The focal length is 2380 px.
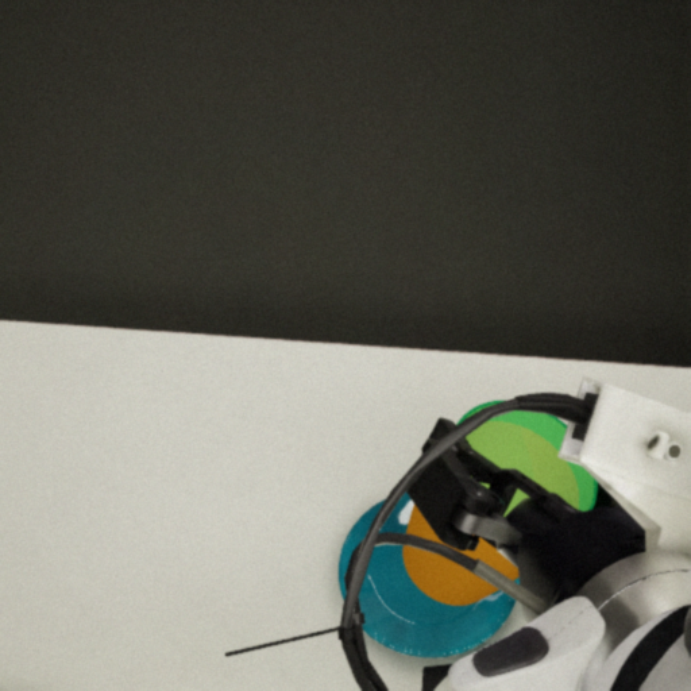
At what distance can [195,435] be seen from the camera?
1352 mm

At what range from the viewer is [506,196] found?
2326 millimetres

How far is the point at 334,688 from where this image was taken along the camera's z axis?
1.28 metres

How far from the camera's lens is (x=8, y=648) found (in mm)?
1293

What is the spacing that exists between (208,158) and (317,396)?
1.03 metres

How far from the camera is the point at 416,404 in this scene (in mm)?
1357

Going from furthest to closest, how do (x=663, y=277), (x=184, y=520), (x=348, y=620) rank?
1. (x=663, y=277)
2. (x=184, y=520)
3. (x=348, y=620)

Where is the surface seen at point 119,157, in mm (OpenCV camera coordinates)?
(-225, -187, 2363)

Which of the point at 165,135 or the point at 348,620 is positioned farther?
the point at 165,135

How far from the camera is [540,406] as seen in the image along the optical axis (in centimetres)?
95.9

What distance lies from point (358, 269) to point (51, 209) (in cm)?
31.0

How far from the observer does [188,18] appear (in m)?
2.44

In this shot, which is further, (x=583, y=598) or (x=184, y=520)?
(x=184, y=520)

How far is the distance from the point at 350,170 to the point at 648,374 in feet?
3.34

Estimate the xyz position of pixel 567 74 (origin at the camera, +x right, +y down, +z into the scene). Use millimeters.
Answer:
(223, -272, 2393)

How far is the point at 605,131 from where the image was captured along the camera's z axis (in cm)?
235.9

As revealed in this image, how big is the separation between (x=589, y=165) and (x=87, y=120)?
50.3 cm

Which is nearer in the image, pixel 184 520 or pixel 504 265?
pixel 184 520

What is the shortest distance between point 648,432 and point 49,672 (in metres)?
0.44

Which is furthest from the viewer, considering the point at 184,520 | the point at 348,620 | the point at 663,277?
the point at 663,277

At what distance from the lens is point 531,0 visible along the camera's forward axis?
244.0cm

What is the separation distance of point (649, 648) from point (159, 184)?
57.52 inches

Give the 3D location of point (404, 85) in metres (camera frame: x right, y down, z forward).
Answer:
(0.059, -0.261, 2.394)
